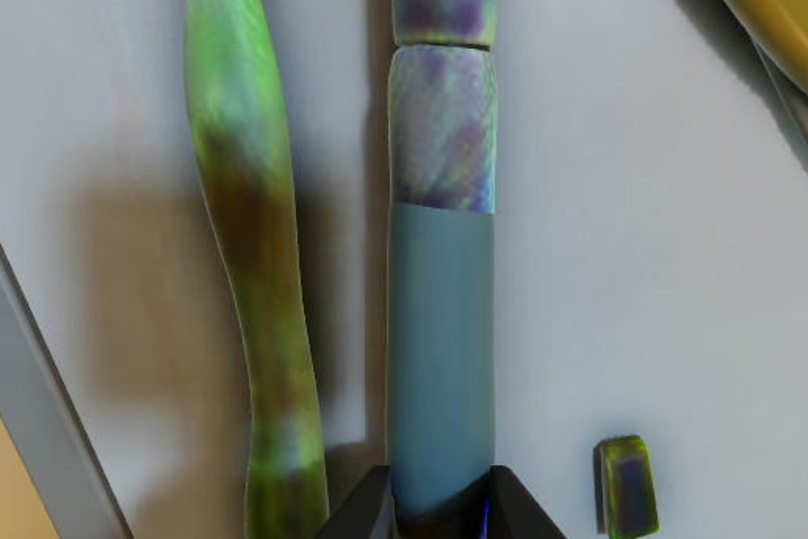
The alignment correction needed for the green toothbrush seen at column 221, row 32 in the gripper's own frame is 3.0 centimeters left and 6.9 centimeters up.
The depth of the small dark green block is 12.8 centimeters.
The lateral move that lines the hand up with the small dark green block is 3.4 centimeters right.
Ignoring sideways offset, the green toothbrush is ahead of the fingertips along the gripper's axis by 1.9 centimeters.
